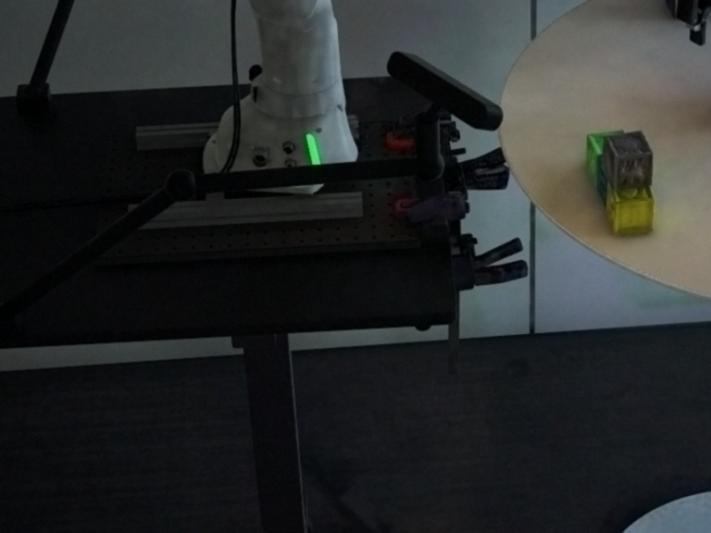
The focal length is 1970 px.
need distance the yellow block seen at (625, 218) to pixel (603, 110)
I'd say 0.30 m.
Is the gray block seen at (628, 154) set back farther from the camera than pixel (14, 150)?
No
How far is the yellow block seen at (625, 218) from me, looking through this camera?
It's about 2.64 m away.
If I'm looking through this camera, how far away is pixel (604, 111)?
The camera is 2.89 m from pixel (604, 111).
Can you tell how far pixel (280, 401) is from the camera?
3.09 m from the camera.
